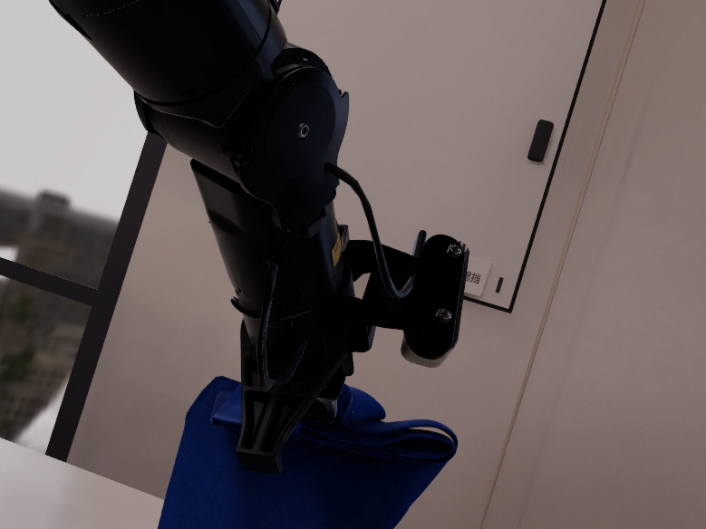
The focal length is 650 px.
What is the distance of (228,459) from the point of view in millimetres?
480

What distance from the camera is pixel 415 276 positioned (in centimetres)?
33.0

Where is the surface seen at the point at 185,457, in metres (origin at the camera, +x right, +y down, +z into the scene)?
(-0.125, 0.145, 0.490)

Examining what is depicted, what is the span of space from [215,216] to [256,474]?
0.25 metres

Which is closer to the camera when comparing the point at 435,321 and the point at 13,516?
the point at 435,321

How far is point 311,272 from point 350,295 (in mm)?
39

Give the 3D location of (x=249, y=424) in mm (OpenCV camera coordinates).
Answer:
(-52, 81, 329)

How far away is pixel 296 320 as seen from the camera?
32.1 centimetres

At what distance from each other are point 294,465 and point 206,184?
0.851 ft

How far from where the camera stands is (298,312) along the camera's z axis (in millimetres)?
315

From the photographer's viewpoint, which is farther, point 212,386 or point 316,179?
point 212,386

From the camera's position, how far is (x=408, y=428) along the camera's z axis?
1.436 feet

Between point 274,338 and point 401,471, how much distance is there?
16.7 cm

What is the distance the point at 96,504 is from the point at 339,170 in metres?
0.64

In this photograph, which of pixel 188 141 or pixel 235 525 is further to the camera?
pixel 235 525

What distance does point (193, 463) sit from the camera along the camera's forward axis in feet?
1.59

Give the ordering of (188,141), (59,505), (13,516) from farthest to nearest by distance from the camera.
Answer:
(59,505) → (13,516) → (188,141)

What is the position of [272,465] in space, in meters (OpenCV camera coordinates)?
(-0.039, 0.098, 0.317)

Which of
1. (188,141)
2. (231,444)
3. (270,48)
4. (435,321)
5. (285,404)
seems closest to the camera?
(270,48)

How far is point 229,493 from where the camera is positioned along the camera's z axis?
1.539 feet

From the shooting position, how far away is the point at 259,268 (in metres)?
0.29

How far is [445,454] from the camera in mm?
433
